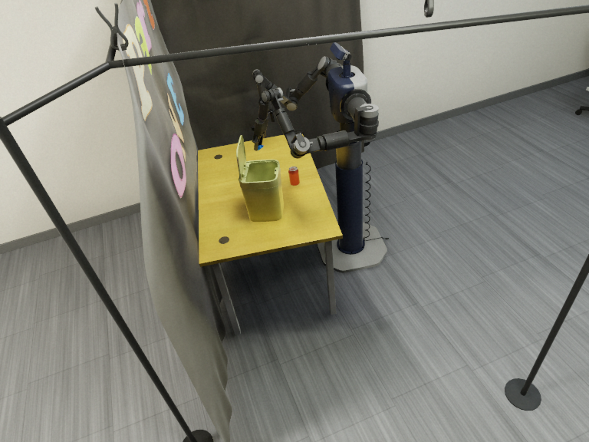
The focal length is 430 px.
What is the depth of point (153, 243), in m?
1.500
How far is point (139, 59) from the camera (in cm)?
126.5
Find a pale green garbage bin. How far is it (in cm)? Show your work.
Pixel: (255, 183)
Endpoints: (238, 180), (280, 175)
Apparent span = √((280 - 238)² + (180 - 175)²) = 42 px
Actual span ≈ 22.9 cm
Depth = focal length · actual span / apparent span = 430 · 22.9 / 42 = 234.5 cm
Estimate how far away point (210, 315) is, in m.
2.377
